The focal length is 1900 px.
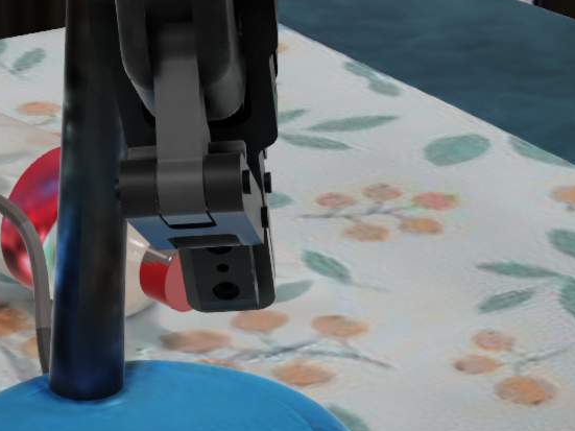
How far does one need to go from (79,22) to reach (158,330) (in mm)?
172

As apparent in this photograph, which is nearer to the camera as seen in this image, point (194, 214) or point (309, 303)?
point (194, 214)

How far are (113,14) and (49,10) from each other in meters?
0.764

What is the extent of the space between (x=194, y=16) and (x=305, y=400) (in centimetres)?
24.1

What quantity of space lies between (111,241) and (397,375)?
0.455 ft

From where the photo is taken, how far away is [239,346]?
680 mm

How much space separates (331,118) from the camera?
0.906m

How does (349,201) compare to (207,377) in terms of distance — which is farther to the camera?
(349,201)

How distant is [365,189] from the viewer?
0.823 meters

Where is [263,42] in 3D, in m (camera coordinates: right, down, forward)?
(-0.005, -0.037, 0.402)

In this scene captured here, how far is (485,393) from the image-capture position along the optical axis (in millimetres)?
654

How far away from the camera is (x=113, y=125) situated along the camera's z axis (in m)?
0.560

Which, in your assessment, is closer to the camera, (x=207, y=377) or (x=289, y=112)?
(x=207, y=377)

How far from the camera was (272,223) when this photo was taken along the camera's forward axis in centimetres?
78.5

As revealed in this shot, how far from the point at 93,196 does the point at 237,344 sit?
133 millimetres

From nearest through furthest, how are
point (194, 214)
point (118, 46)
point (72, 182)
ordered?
point (194, 214), point (118, 46), point (72, 182)

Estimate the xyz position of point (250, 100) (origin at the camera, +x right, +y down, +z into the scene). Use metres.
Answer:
(-0.008, -0.025, 0.414)

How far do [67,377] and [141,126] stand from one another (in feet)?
0.592

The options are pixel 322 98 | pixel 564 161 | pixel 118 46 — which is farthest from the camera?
pixel 322 98

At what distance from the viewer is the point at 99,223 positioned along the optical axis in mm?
568

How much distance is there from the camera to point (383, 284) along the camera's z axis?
0.734m

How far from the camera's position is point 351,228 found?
0.784 m

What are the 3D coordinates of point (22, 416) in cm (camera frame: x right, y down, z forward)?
(-8.0, 6.1, 57.4)
